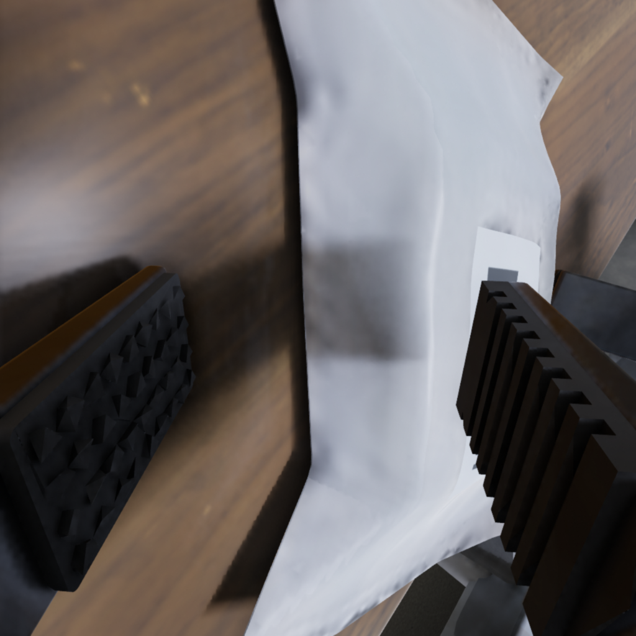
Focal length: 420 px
Camera-to-spot at pixel <102, 567> range? Use cm.

around 8.4 cm

Camera-to-spot at pixel <188, 179> range? Use cm.

around 8.4 cm

Camera-to-spot at pixel <414, 146> range? Use cm.

around 8.2 cm

Camera-to-spot at pixel <245, 559> range? Use cm.

around 10.7 cm

Camera-to-spot at pixel <334, 383> range? Use cm.

around 9.8 cm

Camera-to-spot at pixel <188, 80> range? Use cm.

around 8.1 cm

